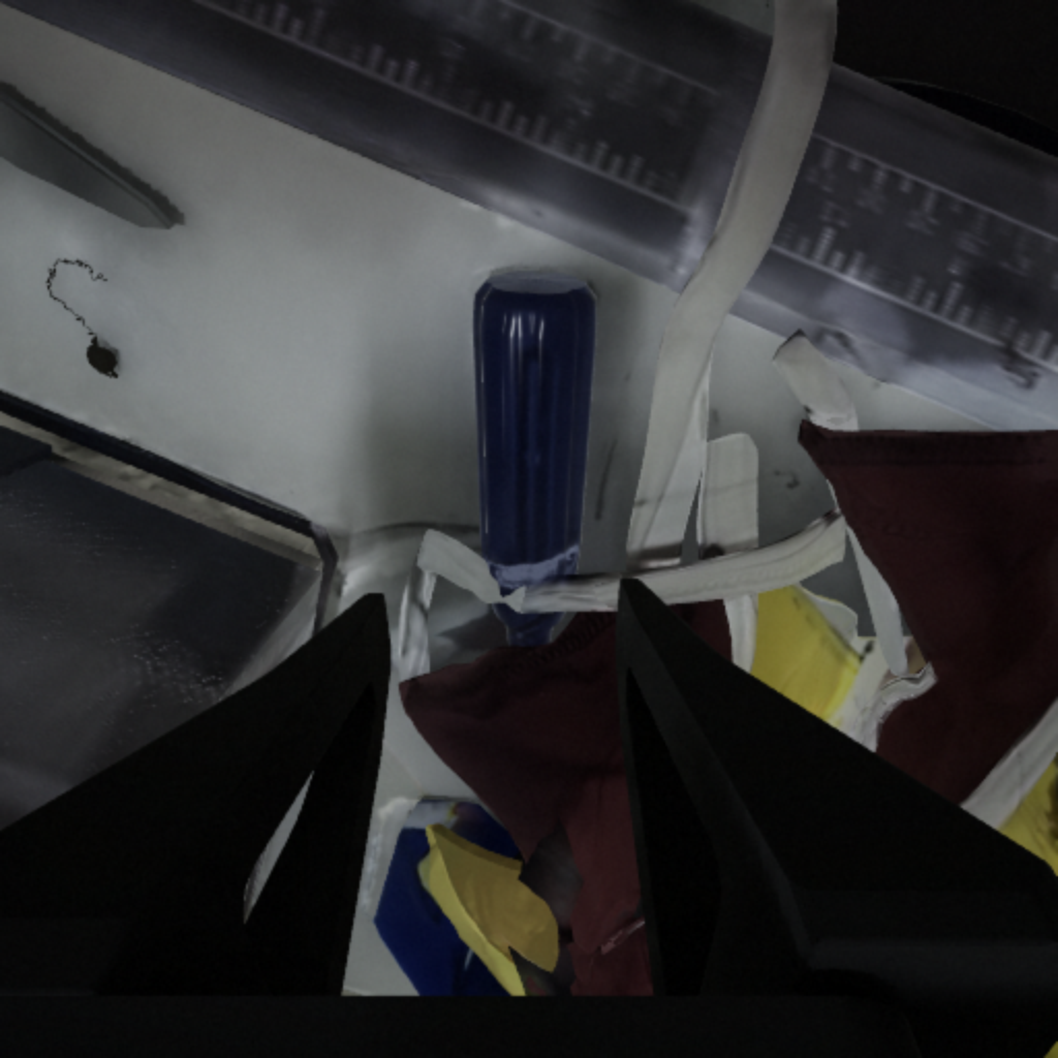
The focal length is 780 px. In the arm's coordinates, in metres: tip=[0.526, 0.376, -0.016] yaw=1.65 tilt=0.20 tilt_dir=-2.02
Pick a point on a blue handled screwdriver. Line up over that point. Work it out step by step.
Blue handled screwdriver: pixel (523, 368)
Where the gripper would land: (533, 528)
Gap right in the picture ≈ -0.001 m
Gap up in the picture ≈ 0.032 m
Picture right, in the arm's axes = (cos(yaw), sin(yaw)) = (cos(1.65), sin(1.65)) = (-0.079, 0.997)
Picture up, in the arm's axes = (-sin(yaw), cos(yaw)) = (-0.997, -0.079)
Move = gap right × picture right + gap up × picture up = -0.001 × (-0.079, 0.997) + 0.032 × (-0.997, -0.079) = (-0.032, -0.004) m
Goal = tip + move = (0.526, 0.376) + (-0.032, -0.004) = (0.494, 0.372) m
Distance to move = √((-0.032)² + (-0.004)²) = 0.032 m
Lined up already (within 0.02 m)? 0.032 ≥ 0.02, so no
